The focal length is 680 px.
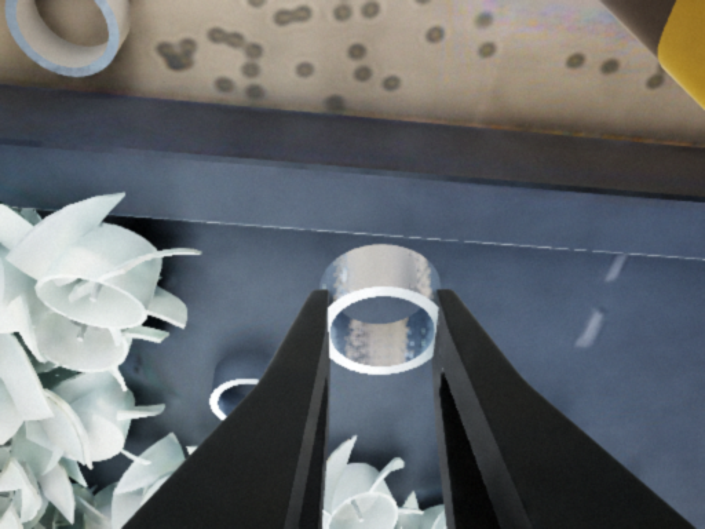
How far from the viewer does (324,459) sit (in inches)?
4.54

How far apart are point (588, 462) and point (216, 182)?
10.3cm

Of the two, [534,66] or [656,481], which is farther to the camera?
[656,481]

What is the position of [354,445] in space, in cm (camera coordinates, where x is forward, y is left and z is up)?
(23.9, -0.1, -6.4)

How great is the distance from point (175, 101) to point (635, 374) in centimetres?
16.2

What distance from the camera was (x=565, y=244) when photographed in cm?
16.6

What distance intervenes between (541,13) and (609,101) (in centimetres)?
3.1

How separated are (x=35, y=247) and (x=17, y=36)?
46mm

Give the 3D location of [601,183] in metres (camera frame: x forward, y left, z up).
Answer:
(0.158, -0.058, 0.019)

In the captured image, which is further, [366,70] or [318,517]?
[366,70]

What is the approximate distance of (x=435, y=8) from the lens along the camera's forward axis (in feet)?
0.51

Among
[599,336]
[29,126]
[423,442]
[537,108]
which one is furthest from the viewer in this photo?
[423,442]

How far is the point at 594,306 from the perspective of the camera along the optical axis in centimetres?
19.8

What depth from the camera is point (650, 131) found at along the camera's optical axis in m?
0.18

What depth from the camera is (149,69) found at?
165 millimetres

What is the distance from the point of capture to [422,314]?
13.4 cm

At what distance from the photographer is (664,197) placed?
0.517 feet
